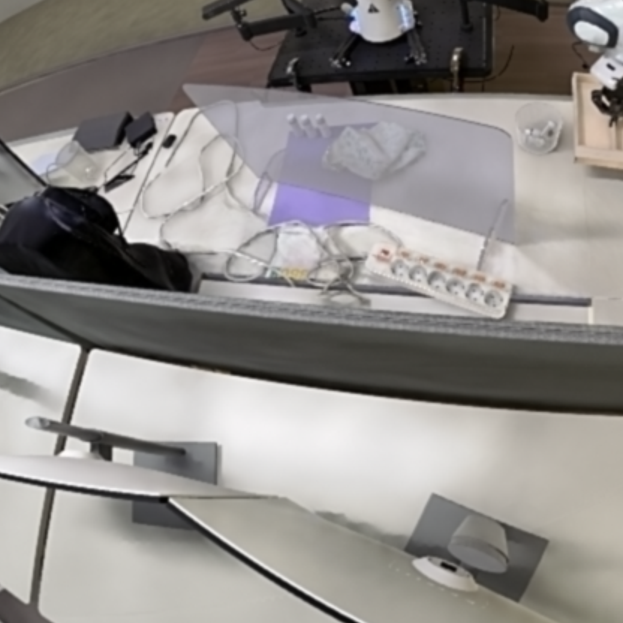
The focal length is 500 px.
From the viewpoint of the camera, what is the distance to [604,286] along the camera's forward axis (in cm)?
89.5

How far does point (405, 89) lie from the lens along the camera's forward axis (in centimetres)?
172.2

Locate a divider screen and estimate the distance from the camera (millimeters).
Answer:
(427,171), 887 millimeters

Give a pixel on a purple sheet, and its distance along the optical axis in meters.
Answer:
(292, 204), 1.234 meters

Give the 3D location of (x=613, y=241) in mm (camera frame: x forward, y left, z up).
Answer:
(919, -644, 144)

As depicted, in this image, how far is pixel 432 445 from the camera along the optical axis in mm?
912

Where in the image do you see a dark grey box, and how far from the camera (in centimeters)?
[95,134], 161.3 centimeters

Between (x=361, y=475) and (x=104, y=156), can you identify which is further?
(x=104, y=156)

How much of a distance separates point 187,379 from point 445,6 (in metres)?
1.333

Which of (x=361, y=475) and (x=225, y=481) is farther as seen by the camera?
(x=225, y=481)

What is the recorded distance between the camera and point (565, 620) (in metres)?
0.700

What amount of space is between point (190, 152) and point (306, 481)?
3.369 feet

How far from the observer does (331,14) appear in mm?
1466

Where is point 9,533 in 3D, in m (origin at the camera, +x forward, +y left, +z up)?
(1.183, 0.900, -0.653)

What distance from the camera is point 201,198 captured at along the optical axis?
1343 mm

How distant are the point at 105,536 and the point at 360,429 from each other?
2.293 feet

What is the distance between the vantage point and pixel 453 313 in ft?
3.255

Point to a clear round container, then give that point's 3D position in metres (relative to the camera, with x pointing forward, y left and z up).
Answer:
(535, 120), at (1.075, -0.547, 0.472)

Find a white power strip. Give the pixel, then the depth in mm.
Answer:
[439, 283], 1000 mm

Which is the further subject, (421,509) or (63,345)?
(63,345)

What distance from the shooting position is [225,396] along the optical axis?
110.4cm

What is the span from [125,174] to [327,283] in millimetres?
871
